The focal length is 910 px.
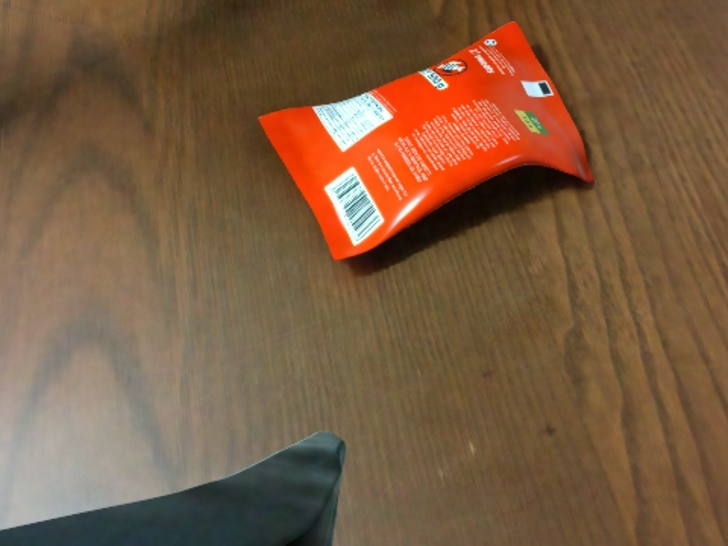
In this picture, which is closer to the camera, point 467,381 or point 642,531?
point 642,531

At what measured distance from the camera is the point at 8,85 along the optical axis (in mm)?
549

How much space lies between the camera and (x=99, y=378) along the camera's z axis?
424mm

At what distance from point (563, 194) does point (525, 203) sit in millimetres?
21

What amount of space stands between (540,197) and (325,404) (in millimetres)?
163

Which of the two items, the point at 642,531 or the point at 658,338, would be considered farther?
the point at 658,338

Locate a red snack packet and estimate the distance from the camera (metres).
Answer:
(507, 123), 0.468 metres

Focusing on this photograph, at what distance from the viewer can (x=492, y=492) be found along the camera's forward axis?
38.3cm

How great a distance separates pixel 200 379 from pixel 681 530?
21.8 cm

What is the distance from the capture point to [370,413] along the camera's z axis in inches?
16.05

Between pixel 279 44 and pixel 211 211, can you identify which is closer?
pixel 211 211

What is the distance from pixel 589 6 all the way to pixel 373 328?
0.899ft

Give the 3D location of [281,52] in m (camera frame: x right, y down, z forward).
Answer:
(-0.050, -0.135, 0.557)

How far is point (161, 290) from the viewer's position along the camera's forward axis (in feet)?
1.487

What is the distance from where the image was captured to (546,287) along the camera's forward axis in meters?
0.445

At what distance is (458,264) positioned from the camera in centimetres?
45.5

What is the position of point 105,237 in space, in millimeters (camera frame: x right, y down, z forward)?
(-134, -19, 475)

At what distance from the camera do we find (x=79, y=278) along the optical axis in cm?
46.0
